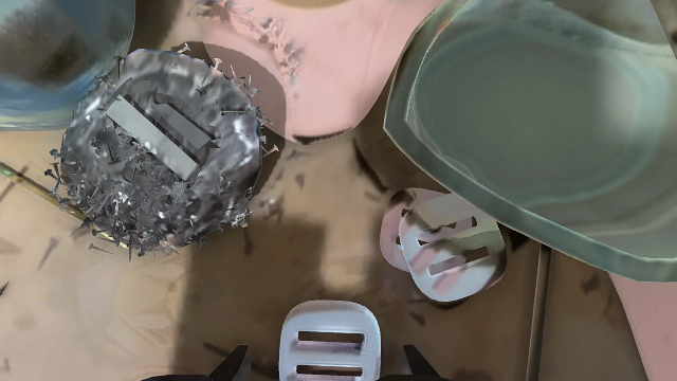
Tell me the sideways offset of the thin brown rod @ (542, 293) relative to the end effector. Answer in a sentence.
The side offset from the fingertips to the thin brown rod @ (542, 293) works out to 0.094m to the right.

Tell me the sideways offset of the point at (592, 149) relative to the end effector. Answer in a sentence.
The side offset from the fingertips to the point at (592, 149) works out to 0.120m to the right.

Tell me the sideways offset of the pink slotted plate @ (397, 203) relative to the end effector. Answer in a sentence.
The side offset from the fingertips to the pink slotted plate @ (397, 203) works out to 0.032m to the right.

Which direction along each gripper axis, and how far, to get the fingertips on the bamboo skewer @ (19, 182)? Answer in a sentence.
Measured from the fingertips in the gripper's own frame, the bamboo skewer @ (19, 182) lies 0.141m to the left, 0.056m up and 0.046m forward.

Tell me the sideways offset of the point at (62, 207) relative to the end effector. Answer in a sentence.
The side offset from the fingertips to the point at (62, 207) works out to 0.110m to the left.

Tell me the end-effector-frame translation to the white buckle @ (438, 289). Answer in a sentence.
The fingertips will meet the white buckle @ (438, 289) after a gripper-frame move of 0.048m to the right, 0.015m up and 0.022m forward.

